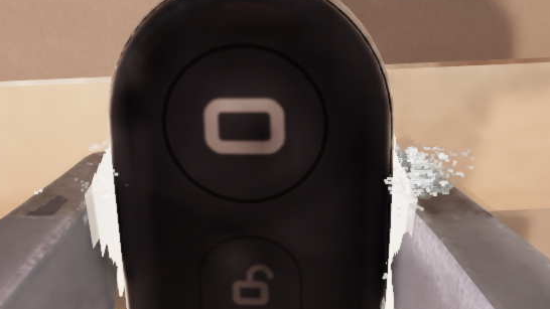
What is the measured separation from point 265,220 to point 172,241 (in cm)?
1.2

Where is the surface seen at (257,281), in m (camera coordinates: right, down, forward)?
(-0.002, 0.016, 0.098)

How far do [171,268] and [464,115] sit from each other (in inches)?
3.70

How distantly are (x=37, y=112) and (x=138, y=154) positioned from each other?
7.3 cm

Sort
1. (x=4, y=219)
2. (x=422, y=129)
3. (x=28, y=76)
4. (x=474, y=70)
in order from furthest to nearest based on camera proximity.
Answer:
(x=28, y=76) → (x=422, y=129) → (x=474, y=70) → (x=4, y=219)

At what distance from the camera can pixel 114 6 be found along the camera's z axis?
179 millimetres

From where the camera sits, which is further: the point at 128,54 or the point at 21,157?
the point at 21,157

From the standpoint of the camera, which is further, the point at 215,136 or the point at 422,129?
the point at 422,129

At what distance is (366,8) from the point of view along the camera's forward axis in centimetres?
18.6

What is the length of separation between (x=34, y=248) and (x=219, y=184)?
0.98 inches

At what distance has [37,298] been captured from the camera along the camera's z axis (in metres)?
0.074

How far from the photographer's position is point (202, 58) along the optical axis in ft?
0.290

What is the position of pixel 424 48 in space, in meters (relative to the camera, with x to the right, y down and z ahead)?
(0.040, -0.028, 0.206)

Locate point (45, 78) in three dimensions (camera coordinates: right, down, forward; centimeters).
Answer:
(-6.2, -2.1, 20.7)

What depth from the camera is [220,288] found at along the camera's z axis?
99 millimetres

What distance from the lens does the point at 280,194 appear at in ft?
0.306

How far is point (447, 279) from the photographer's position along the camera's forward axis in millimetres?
78

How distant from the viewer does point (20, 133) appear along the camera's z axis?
0.543 feet

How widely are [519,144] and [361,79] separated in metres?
0.109

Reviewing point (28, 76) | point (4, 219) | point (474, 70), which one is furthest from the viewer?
point (28, 76)

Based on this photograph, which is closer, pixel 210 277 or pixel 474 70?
pixel 210 277

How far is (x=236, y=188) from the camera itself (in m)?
0.093
